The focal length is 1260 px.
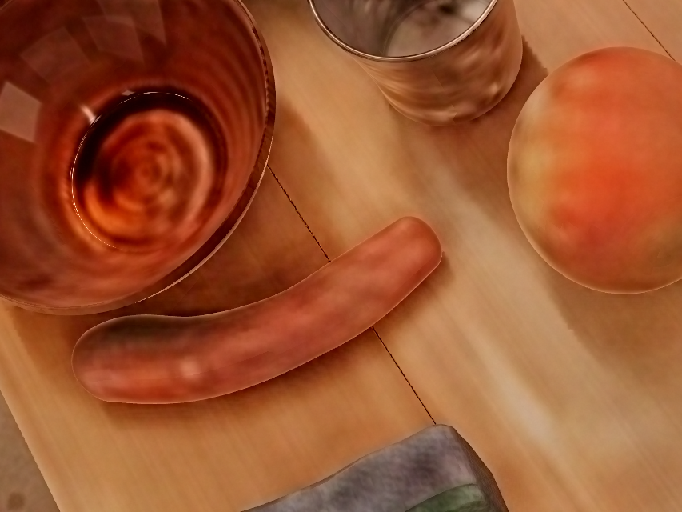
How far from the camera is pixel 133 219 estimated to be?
52.3 centimetres

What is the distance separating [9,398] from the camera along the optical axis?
52.1 cm

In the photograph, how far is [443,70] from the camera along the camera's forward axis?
44.2cm

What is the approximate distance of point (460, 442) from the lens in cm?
40.8

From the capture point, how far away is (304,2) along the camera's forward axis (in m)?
0.536

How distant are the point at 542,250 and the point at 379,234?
0.070 meters

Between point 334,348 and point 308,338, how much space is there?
0.075 ft

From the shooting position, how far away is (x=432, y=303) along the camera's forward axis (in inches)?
19.08

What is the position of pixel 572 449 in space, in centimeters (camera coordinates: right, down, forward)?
(8.3, 7.0, 45.6)

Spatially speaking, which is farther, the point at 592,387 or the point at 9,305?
the point at 9,305

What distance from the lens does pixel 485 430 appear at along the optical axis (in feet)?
1.529

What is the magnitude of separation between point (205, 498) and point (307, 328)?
80 millimetres

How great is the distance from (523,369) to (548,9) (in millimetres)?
146

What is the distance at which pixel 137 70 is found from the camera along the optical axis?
1.750 ft

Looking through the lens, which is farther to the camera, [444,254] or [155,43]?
[155,43]

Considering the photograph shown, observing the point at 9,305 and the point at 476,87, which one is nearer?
the point at 476,87

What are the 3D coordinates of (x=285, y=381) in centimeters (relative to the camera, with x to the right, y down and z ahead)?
(-2.2, 4.9, 49.2)
